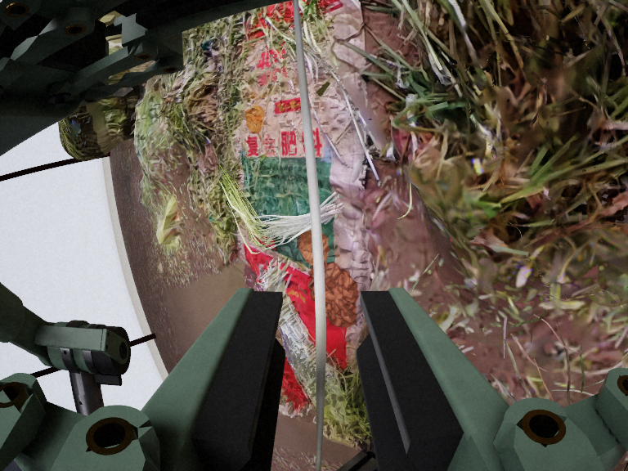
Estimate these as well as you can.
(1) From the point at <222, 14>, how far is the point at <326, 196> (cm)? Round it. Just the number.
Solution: 60
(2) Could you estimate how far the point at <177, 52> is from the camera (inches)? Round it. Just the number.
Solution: 4
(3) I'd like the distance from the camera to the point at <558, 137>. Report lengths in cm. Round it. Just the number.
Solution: 24
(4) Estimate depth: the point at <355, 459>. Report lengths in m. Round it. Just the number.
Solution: 0.32
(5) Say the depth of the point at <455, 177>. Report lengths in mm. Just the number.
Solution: 342
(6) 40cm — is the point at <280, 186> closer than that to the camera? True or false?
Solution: False.
